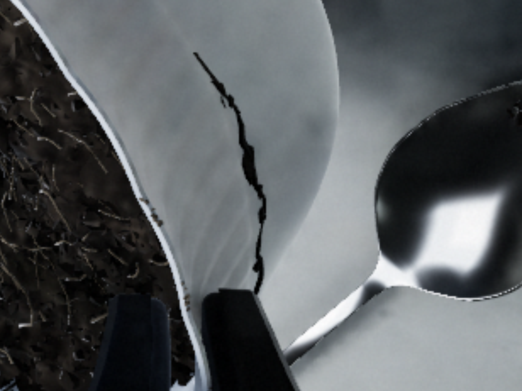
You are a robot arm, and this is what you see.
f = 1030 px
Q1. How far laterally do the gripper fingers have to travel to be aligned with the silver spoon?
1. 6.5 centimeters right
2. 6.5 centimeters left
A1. 1.

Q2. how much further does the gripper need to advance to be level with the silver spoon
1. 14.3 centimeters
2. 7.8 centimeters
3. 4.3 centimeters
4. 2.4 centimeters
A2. 2.

